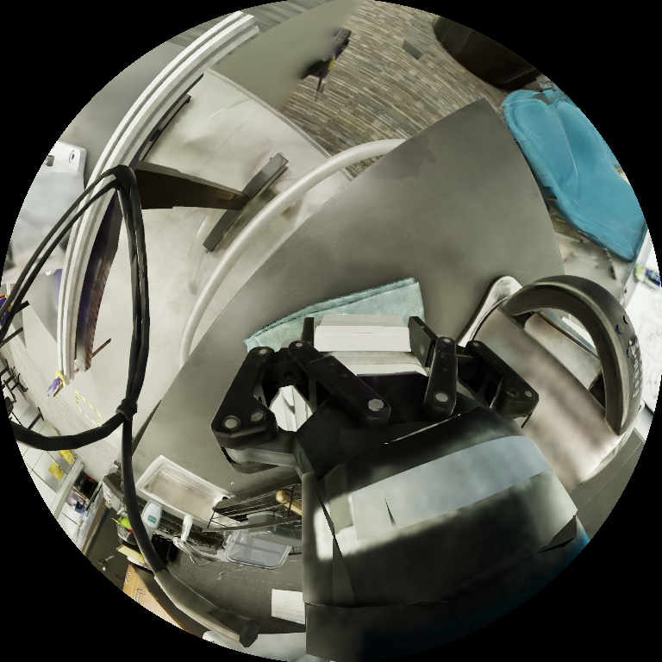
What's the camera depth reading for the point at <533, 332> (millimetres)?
174 millimeters
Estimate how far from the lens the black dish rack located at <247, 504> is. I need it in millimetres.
465 millimeters
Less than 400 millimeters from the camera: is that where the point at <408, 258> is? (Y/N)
Y
